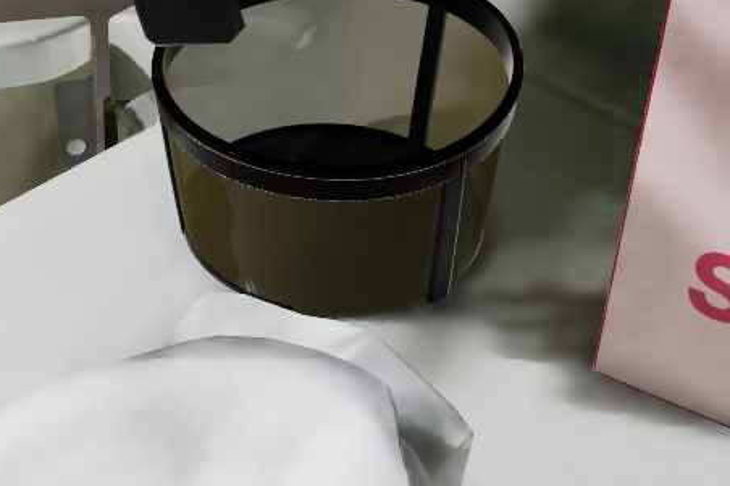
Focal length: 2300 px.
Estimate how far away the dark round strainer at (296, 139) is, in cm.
54.3
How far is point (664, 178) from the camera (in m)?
0.496
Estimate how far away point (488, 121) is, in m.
0.529
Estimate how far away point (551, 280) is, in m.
0.563
